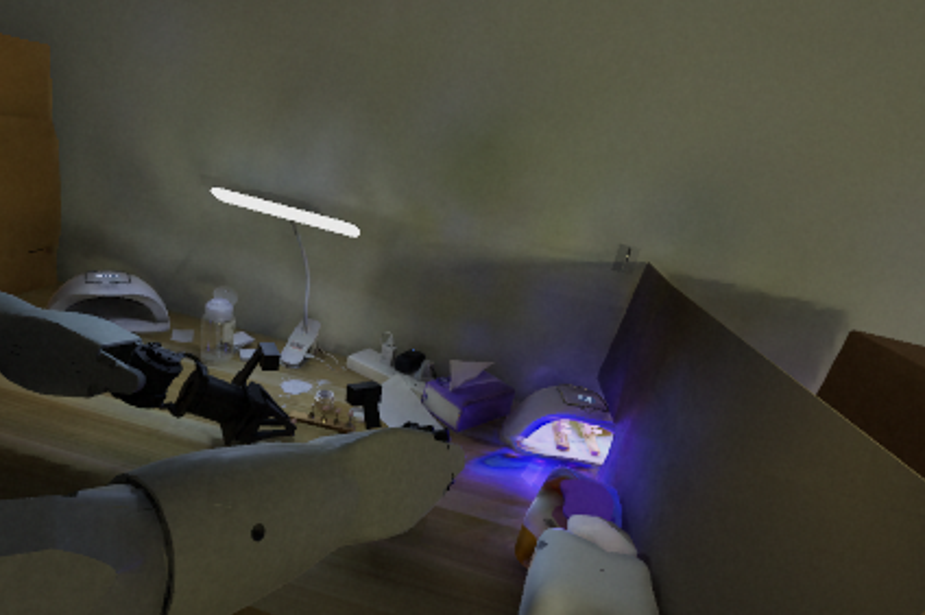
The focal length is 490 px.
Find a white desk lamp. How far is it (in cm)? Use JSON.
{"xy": [306, 343], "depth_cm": 100.7}
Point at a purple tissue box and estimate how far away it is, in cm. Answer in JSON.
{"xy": [470, 404], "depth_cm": 87.0}
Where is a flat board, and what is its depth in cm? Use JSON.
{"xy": [825, 511], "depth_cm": 33.4}
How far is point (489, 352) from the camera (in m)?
1.039
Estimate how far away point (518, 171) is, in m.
0.918
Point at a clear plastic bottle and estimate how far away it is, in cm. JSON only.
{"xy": [219, 330], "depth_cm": 90.8}
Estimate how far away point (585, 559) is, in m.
0.518
